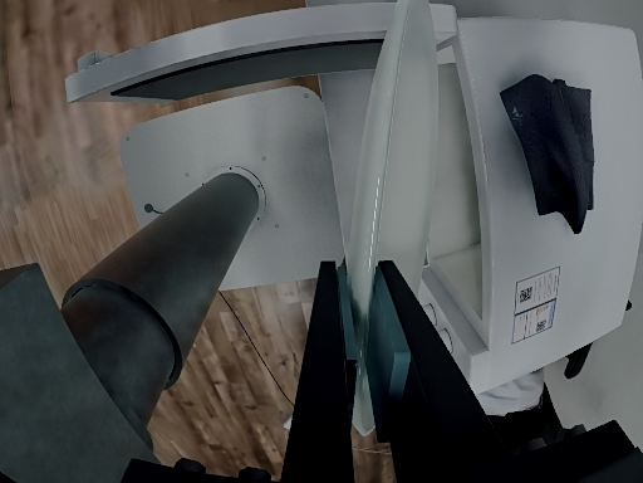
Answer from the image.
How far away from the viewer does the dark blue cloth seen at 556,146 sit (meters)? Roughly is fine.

0.23

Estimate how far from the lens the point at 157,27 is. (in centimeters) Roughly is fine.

100

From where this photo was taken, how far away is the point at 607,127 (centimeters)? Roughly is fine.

24

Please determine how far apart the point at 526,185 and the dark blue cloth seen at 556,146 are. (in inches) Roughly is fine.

2

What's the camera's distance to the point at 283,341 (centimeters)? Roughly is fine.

155

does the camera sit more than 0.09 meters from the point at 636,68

Yes.

